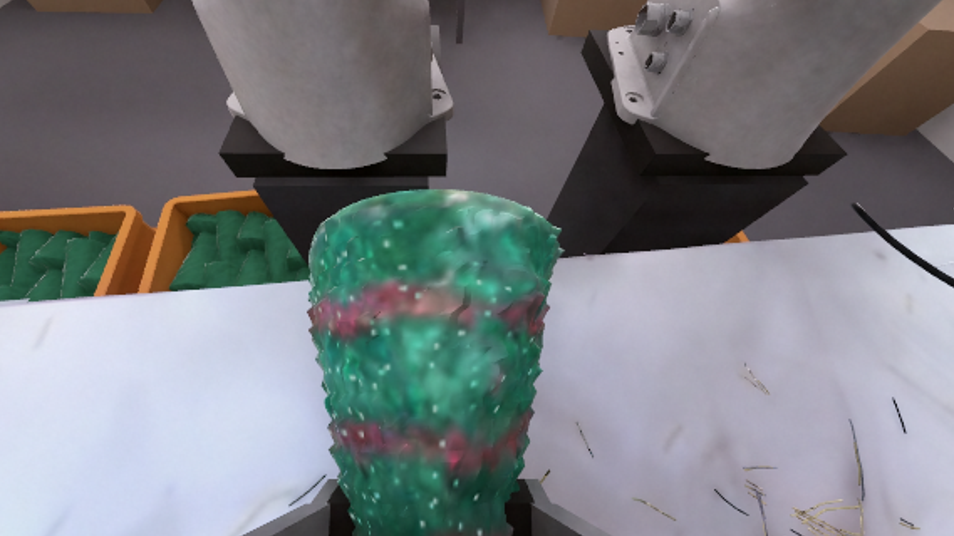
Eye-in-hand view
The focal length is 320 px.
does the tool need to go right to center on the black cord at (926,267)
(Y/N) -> Y.
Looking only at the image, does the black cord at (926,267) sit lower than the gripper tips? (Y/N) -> N.
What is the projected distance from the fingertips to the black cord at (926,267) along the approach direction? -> ~5 centimeters.
